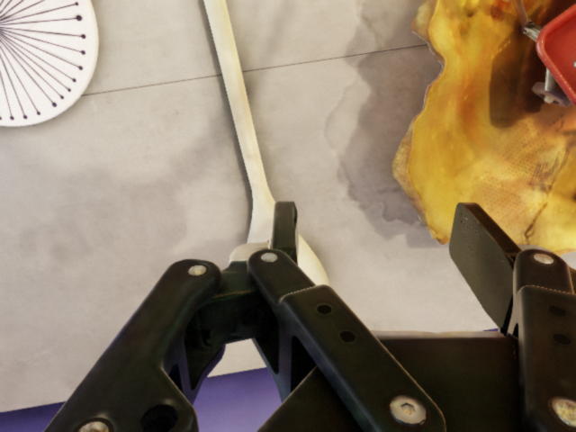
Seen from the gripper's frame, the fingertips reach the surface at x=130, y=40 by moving 11.6 cm to the left, 5.4 cm up and 11.0 cm forward.
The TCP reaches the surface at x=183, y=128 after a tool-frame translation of 9.3 cm to the left, 0.5 cm up and 11.2 cm forward.
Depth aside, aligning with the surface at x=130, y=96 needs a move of 12.1 cm to the left and 2.4 cm up.
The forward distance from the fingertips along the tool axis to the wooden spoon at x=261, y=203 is 10.4 cm.
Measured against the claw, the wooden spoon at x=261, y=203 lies left.
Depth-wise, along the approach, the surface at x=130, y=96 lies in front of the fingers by 10.9 cm.
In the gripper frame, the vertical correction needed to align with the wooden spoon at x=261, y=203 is 4.1 cm down.
